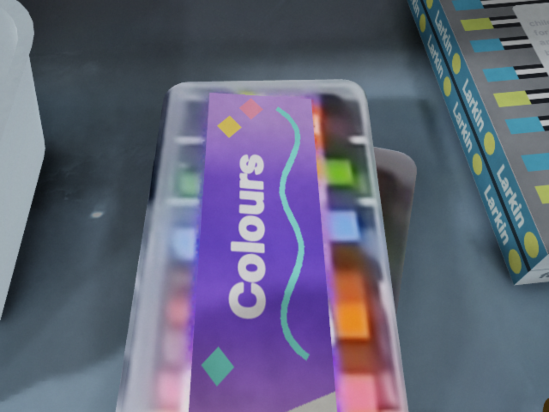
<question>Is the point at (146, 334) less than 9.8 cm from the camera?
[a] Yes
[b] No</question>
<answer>b</answer>
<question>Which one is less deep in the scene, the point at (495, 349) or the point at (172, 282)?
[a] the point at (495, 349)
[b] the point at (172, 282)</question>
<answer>b</answer>
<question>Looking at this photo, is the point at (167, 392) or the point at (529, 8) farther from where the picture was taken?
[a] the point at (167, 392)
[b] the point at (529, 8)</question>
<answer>b</answer>
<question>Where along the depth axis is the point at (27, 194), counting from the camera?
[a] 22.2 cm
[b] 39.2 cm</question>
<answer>a</answer>
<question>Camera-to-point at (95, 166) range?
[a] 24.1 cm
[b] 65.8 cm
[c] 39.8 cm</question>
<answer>a</answer>
